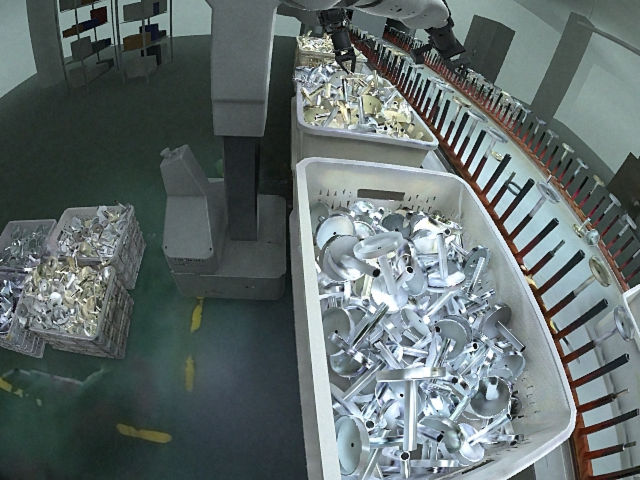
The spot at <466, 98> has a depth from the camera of 150 cm.
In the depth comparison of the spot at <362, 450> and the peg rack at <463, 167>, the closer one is the spot at <362, 450>.
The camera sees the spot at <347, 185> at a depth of 52 cm.
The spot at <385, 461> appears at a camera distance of 28 cm.
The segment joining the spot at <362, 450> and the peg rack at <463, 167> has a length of 77 cm.
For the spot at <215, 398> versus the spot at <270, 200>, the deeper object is the spot at <270, 200>.
